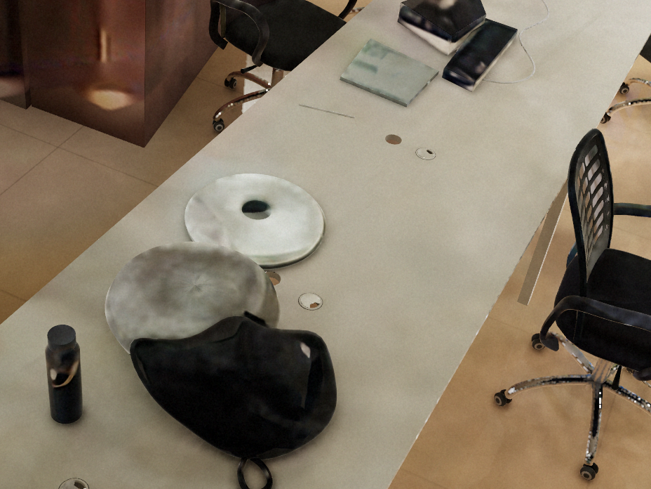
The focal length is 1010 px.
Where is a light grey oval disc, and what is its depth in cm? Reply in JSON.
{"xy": [191, 298], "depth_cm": 238.5}
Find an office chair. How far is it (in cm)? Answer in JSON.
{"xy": [610, 302], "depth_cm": 311.1}
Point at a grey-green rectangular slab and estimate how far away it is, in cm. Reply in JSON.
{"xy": [405, 97], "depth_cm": 339.0}
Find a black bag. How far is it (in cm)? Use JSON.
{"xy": [275, 397], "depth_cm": 222.9}
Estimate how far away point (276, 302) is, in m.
2.457
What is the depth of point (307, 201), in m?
2.878
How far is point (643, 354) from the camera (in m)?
2.956
